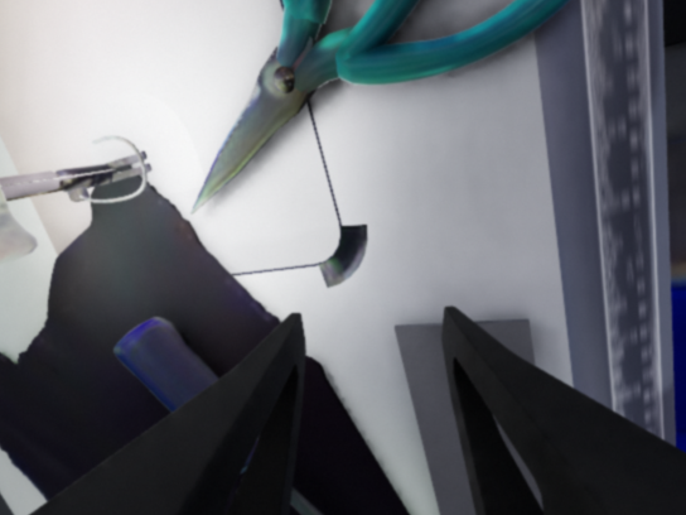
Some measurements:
Input: Self-check: in my camera frame, up or down to aim at the blue handled screwdriver @ column 180, row 378?
Output: down
Input: Which horizontal and vertical shift centers the end effector on the surface at column 52, row 384? Round it.
Output: left 8 inches, down 5 inches
Input: how far left-right is the blue handled screwdriver @ column 180, row 378 relative to the hand
Round it.
Output: left 3 inches
